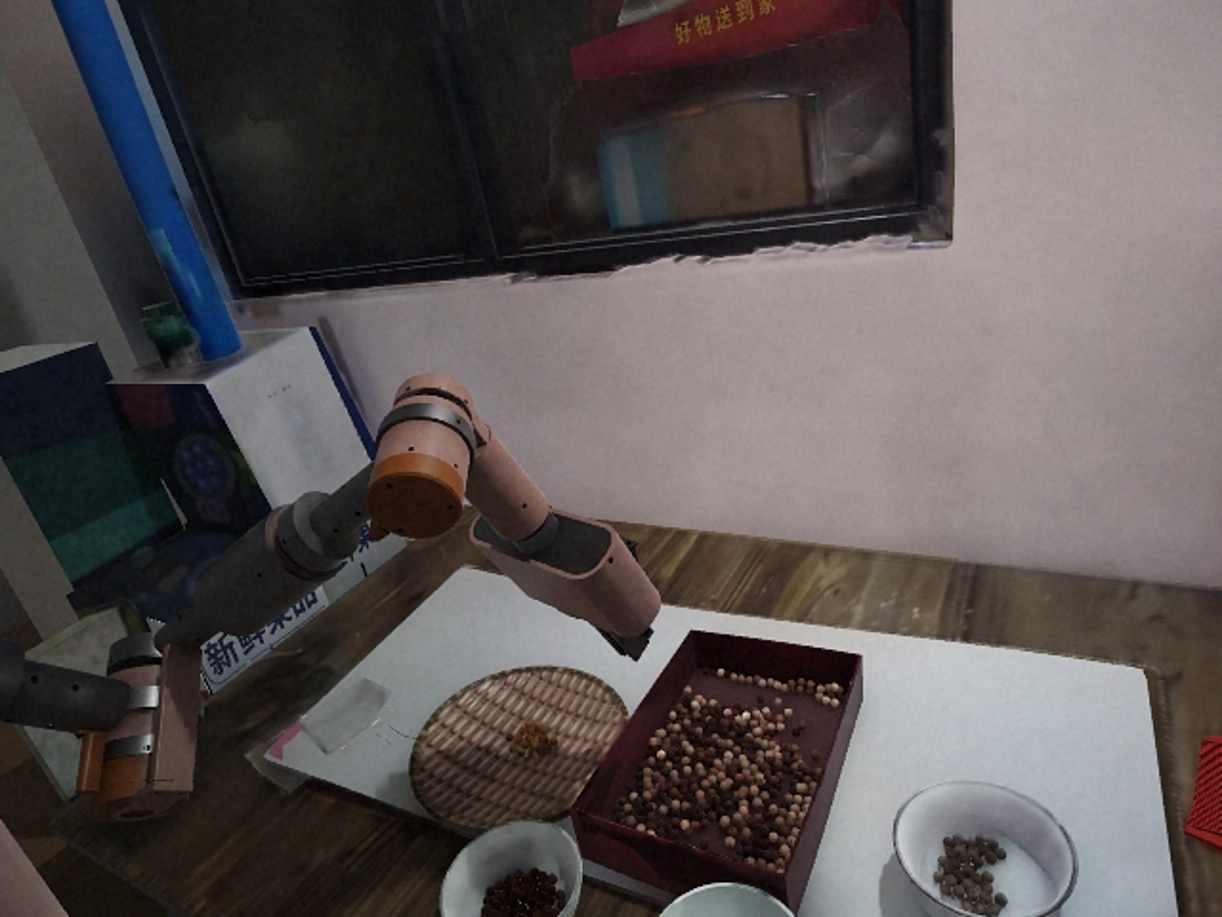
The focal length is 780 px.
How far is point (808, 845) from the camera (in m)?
0.59
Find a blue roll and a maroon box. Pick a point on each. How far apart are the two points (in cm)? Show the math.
Blue roll: at (144, 161), depth ~ 105.0 cm
Maroon box: at (663, 864), depth ~ 59.7 cm
Gap across the image ~ 97.8 cm
Depth gap = 105.0 - 59.7 = 45.3 cm
Distance = sqrt(gap across the image**2 + depth gap**2) = sqrt(97.8**2 + 45.3**2) = 107.8 cm
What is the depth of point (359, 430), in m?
1.29
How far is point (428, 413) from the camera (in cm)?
45.4
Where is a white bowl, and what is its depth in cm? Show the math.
Pixel: (505, 847)
Edges: (449, 868), (582, 868)
Apparent size = 582 - 449 = 133 px
Physical size ~ 10.8 cm
Distance from the camera = focal length * physical size / apparent size = 780 * 10.8 / 133 = 63.3 cm
